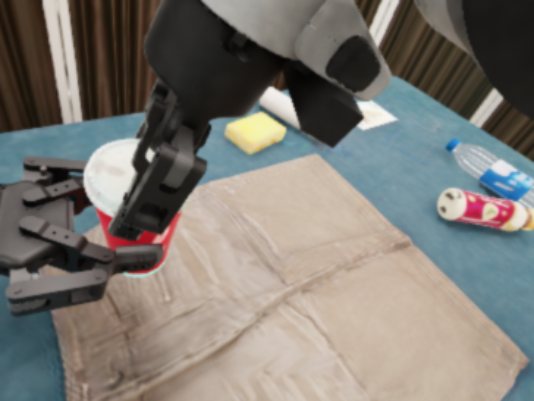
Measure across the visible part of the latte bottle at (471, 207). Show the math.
Actual span: about 16.2 cm
Opposite edges: (438, 201), (530, 220)
Span in the image = sqrt((530 - 438)^2 + (220 - 201)^2) = 94 px
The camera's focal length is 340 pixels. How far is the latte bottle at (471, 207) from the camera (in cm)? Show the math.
Depth = focal length * actual span / span in the image = 340 * 16.2 / 94 = 58.6 cm
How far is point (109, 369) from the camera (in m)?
0.320
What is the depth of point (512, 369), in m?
0.417
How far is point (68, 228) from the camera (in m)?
0.259
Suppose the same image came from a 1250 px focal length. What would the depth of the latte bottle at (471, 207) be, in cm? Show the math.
Depth = focal length * actual span / span in the image = 1250 * 16.2 / 94 = 215.4 cm
